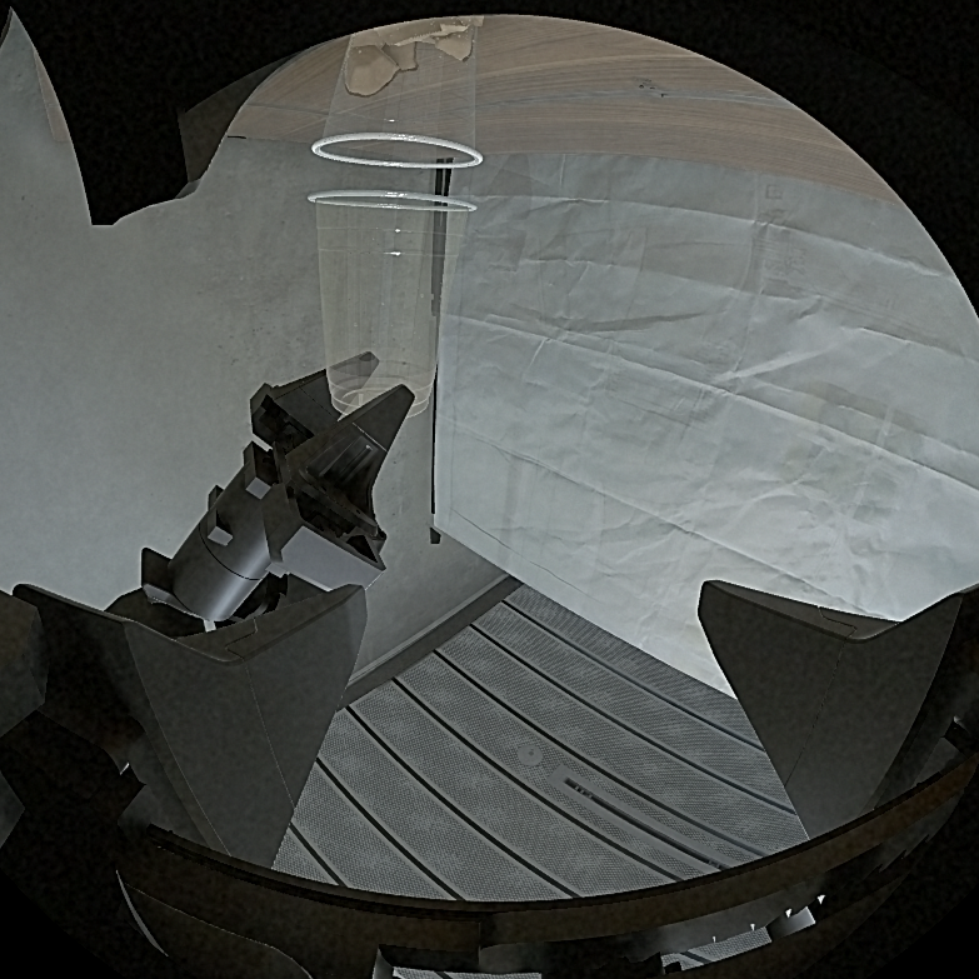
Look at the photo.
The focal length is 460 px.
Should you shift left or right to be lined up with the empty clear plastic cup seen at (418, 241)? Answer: left
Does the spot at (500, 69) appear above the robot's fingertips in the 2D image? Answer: yes
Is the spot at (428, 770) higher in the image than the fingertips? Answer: no
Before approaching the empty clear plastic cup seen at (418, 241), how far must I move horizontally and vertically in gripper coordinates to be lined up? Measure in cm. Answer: 4.8 to the left and 12.5 up
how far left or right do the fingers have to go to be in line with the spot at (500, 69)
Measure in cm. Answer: 0.6 to the left
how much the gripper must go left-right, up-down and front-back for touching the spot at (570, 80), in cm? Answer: 5.9 to the right, 34.2 up and 26.5 forward
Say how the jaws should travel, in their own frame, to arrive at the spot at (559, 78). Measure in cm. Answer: 4.8 to the right, 34.3 up and 26.3 forward
